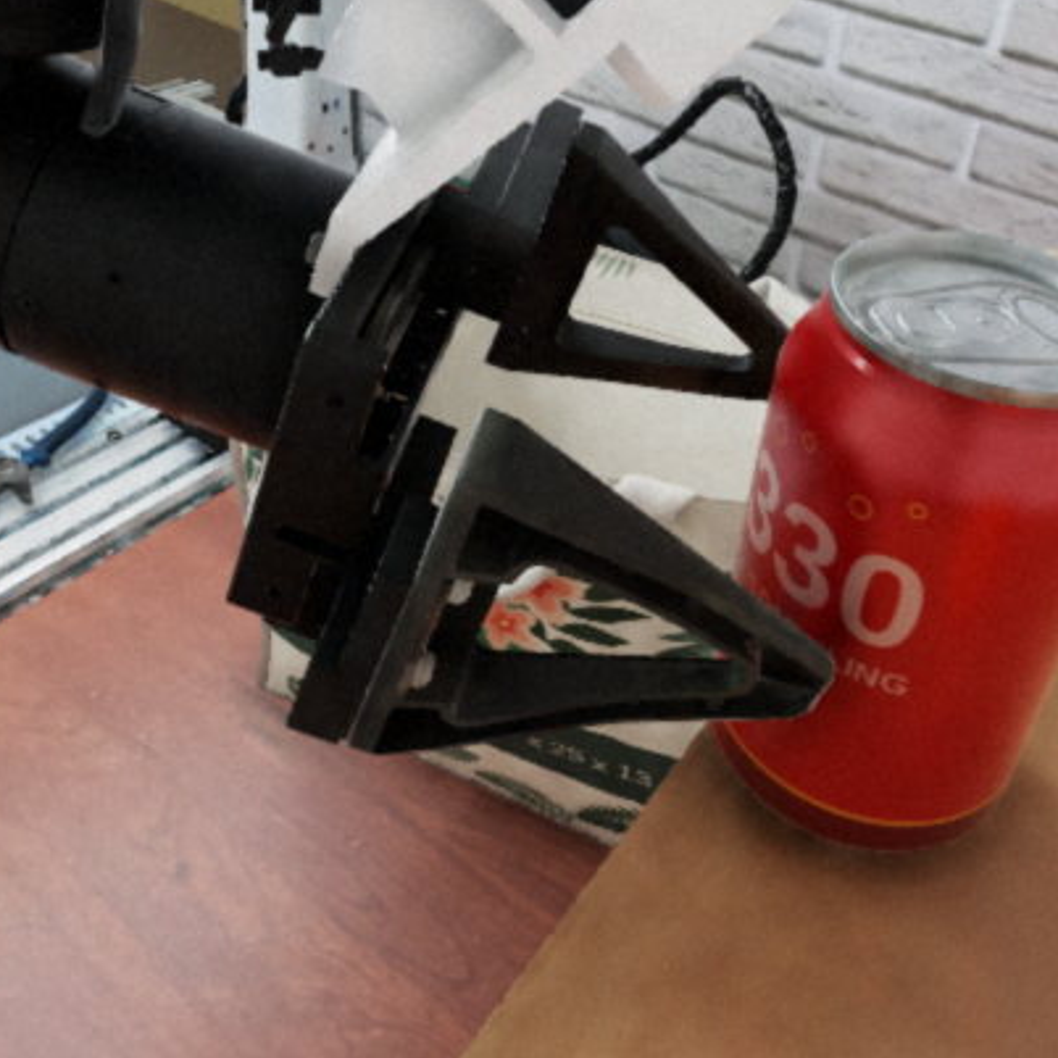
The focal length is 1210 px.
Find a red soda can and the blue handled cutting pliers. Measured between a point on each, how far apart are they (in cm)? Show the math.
Red soda can: at (927, 419), depth ≈ 19.0 cm
Blue handled cutting pliers: at (17, 482), depth ≈ 77.4 cm
Offset in the image plane ≈ 42.8 cm
Depth offset = 77.4 − 19.0 = 58.4 cm
Distance = √(offset in the image plane² + depth offset²) = √(42.8² + 58.4²) = 72.4 cm
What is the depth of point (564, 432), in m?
0.667
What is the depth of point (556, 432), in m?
0.669
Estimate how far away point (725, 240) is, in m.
1.010
